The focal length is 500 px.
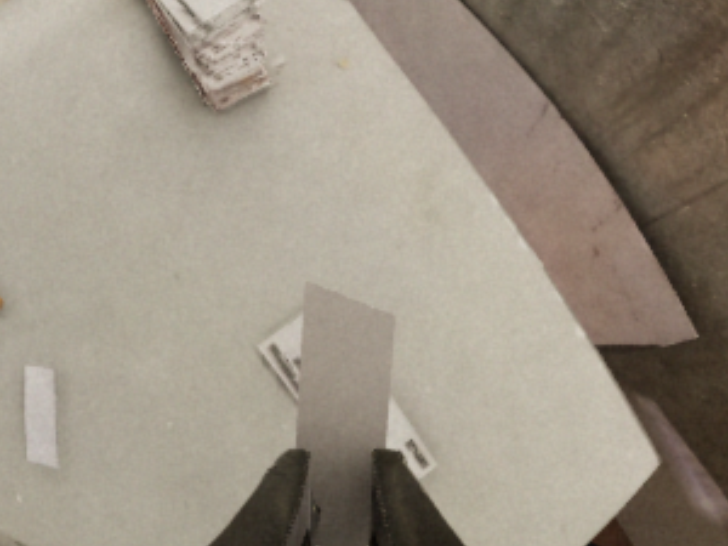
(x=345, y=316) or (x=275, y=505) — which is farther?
(x=345, y=316)

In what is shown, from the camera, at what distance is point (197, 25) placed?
138 millimetres

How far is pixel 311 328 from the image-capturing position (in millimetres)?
84

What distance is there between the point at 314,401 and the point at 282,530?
0.102 ft

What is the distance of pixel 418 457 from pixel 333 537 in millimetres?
119

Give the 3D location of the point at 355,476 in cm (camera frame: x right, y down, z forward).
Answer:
(-0.1, 3.7, 8.7)

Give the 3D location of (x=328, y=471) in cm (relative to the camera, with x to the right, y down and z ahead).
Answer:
(-0.6, 3.6, 8.6)

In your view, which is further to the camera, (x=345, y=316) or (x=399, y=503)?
(x=345, y=316)

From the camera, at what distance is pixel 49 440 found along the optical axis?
0.17 meters

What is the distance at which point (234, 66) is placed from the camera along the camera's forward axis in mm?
174

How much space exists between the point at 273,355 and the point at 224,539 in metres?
0.14

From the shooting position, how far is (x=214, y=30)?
14.6cm

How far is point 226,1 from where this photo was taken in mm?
140

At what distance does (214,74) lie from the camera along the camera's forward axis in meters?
0.17

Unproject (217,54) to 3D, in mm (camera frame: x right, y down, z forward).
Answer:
(-52, -76, 159)

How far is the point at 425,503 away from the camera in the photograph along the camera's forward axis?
63mm

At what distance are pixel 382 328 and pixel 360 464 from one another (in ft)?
0.09

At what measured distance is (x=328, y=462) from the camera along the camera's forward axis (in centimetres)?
8.6

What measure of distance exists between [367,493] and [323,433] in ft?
0.05
